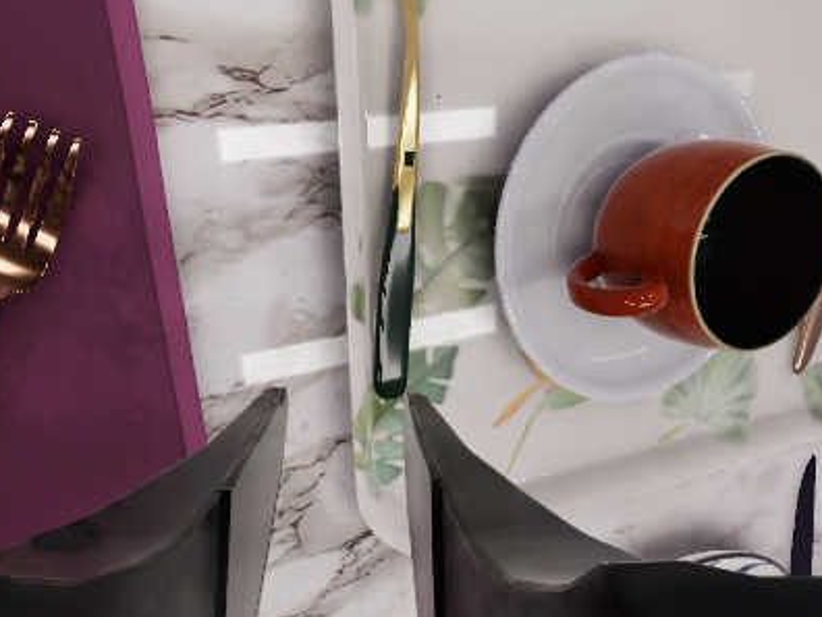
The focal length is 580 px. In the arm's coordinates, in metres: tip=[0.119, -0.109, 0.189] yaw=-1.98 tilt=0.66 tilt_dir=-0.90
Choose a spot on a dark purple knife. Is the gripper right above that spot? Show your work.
Dark purple knife: at (806, 547)
Where the gripper would land: (272, 286)
Error right in the image ≈ 0.349 m
Error up in the image ≈ -0.197 m
Image right, in the arm's axes = (cos(yaw), sin(yaw)) = (cos(-1.98), sin(-1.98)) = (-0.398, -0.917)
Image up, in the arm's axes = (-sin(yaw), cos(yaw)) = (0.917, -0.398)
Move = error right × image right + error up × image up = 0.349 × (-0.398, -0.917) + (-0.197) × (0.917, -0.398) = (-0.320, -0.242) m
Target = tip + move = (0.119, -0.109) + (-0.320, -0.242) = (-0.201, -0.351) m
Distance to move = √((-0.320)² + (-0.242)²) = 0.401 m
Lined up (within 0.02 m)? 0.401 ≥ 0.02, so no
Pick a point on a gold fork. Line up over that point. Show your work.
Gold fork: at (397, 269)
Where the gripper would land: (272, 286)
Error right in the image ≈ 0.047 m
Error up in the image ≈ 0.007 m
Image right, in the arm's axes = (cos(yaw), sin(yaw)) = (cos(-1.98), sin(-1.98)) = (-0.398, -0.917)
Image up, in the arm's axes = (-sin(yaw), cos(yaw)) = (0.917, -0.398)
Move = error right × image right + error up × image up = 0.047 × (-0.398, -0.917) + 0.007 × (0.917, -0.398) = (-0.012, -0.046) m
Target = tip + move = (0.119, -0.109) + (-0.012, -0.046) = (0.107, -0.155) m
Distance to move = √((-0.012)² + (-0.046)²) = 0.048 m
Lined up already (within 0.02 m)? 0.048 ≥ 0.02, so no
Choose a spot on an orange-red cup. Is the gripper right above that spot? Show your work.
Orange-red cup: at (713, 258)
Where the gripper would land: (272, 286)
Error right in the image ≈ 0.196 m
Error up in the image ≈ 0.008 m
Image right, in the arm's axes = (cos(yaw), sin(yaw)) = (cos(-1.98), sin(-1.98)) = (-0.398, -0.917)
Image up, in the arm's axes = (-sin(yaw), cos(yaw)) = (0.917, -0.398)
Move = error right × image right + error up × image up = 0.196 × (-0.398, -0.917) + 0.008 × (0.917, -0.398) = (-0.071, -0.183) m
Target = tip + move = (0.119, -0.109) + (-0.071, -0.183) = (0.048, -0.292) m
Distance to move = √((-0.071)² + (-0.183)²) = 0.196 m
Lined up (within 0.02 m)? 0.196 ≥ 0.02, so no
